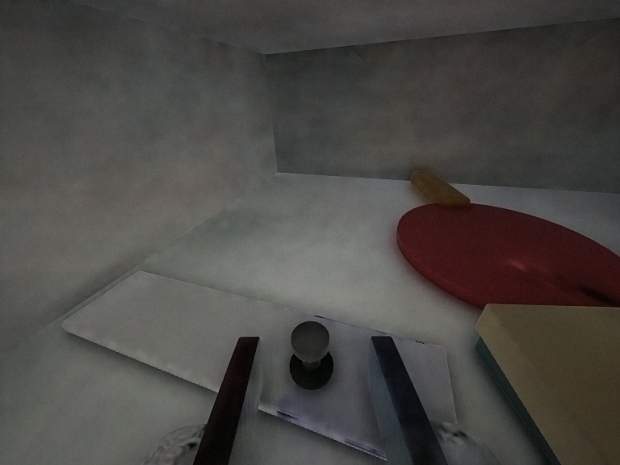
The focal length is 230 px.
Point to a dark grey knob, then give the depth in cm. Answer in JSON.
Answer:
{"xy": [315, 349], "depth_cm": 9.0}

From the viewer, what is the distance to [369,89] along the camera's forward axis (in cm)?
31.3

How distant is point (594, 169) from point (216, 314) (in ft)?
1.446

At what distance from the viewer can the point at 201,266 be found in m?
0.187

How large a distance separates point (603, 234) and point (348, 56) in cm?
32.6

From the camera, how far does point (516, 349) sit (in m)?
0.089

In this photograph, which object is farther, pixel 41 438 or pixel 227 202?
pixel 227 202

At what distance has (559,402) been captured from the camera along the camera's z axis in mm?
73

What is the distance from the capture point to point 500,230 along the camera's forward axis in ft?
0.658

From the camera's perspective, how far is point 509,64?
0.859 feet

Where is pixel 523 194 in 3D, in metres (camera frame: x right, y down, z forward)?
(0.266, -0.047, 0.293)

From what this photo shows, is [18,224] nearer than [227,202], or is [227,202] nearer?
[18,224]

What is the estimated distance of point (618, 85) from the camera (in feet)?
0.804

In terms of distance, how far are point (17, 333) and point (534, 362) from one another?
24.6 cm

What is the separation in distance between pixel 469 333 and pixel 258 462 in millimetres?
118

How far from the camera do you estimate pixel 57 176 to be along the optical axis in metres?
0.138

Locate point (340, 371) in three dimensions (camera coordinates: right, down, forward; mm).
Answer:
(13, 62, 105)

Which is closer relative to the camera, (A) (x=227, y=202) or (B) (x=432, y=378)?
(B) (x=432, y=378)
